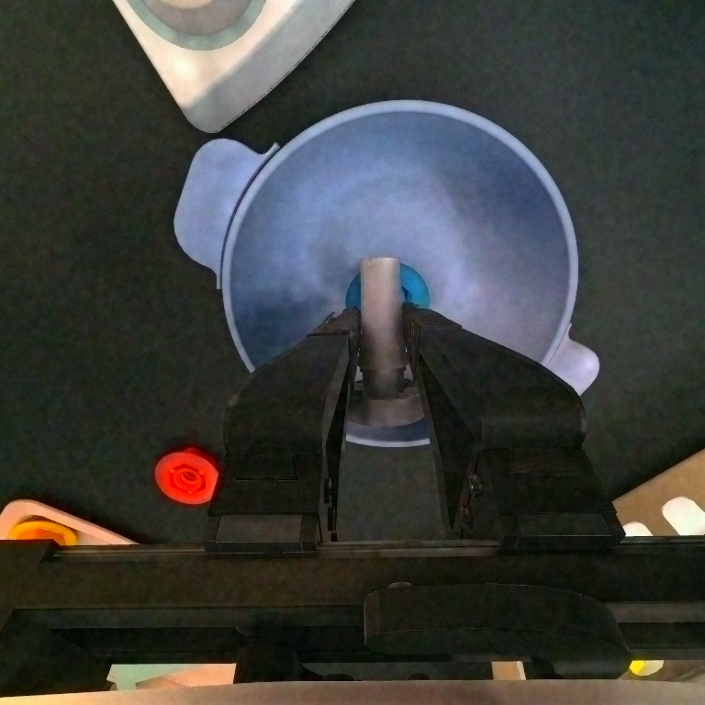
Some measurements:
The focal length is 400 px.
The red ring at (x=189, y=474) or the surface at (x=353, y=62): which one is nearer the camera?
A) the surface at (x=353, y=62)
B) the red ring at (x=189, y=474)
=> A) the surface at (x=353, y=62)
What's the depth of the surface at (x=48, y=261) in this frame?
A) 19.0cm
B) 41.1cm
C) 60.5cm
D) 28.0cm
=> A) 19.0cm
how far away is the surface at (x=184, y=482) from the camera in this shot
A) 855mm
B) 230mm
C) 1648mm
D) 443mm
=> B) 230mm
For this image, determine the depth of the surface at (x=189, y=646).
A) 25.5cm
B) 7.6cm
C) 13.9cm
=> B) 7.6cm
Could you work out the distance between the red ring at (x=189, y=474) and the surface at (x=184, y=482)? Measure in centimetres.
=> 0.7cm
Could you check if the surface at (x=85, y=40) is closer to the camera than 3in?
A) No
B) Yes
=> A) No
